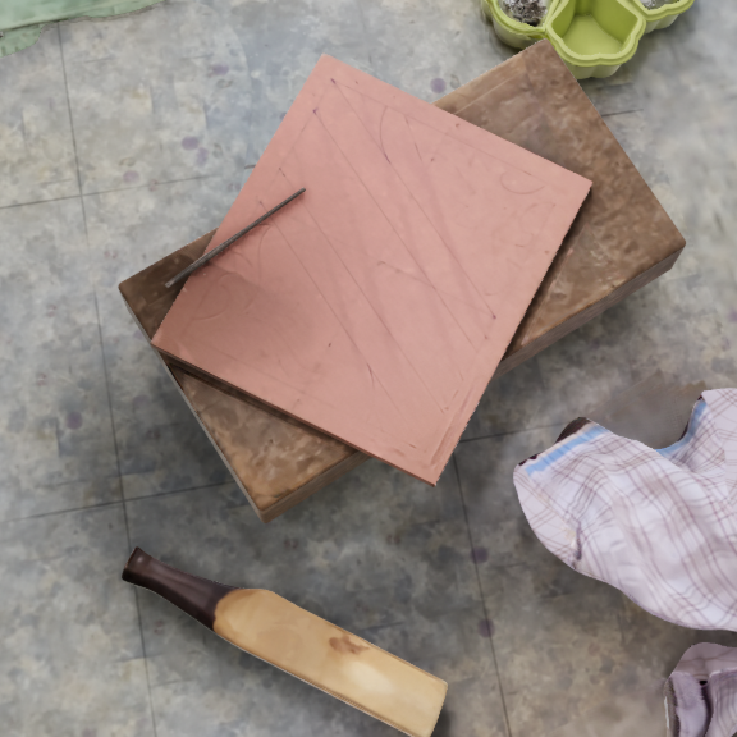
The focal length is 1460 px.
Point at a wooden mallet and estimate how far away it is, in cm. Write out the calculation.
Location: (404, 695)
Edge pixels: (130, 555), (438, 714)
Apparent size = √((438 − 130)² + (714 − 555)²) = 347 px
True size ≈ 30.6 cm
Distance from the camera = focal length × true size ÷ apparent size = 1460 × 30.6 ÷ 347 = 128.7 cm
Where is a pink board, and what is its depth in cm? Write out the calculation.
Location: (440, 279)
Edge pixels: (291, 416), (449, 112)
Apparent size = √((449 − 291)² + (416 − 112)²) = 343 px
True size ≈ 31.8 cm
Distance from the camera = focal length × true size ÷ apparent size = 1460 × 31.8 ÷ 343 = 135.4 cm
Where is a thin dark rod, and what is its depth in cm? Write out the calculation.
Location: (234, 238)
Edge pixels: (165, 286), (305, 190)
Apparent size = √((305 − 165)² + (286 − 190)²) = 170 px
True size ≈ 15.1 cm
Distance from the camera = focal length × true size ÷ apparent size = 1460 × 15.1 ÷ 170 = 129.7 cm
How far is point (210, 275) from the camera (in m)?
1.27
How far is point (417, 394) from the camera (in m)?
1.25
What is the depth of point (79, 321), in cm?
140.9
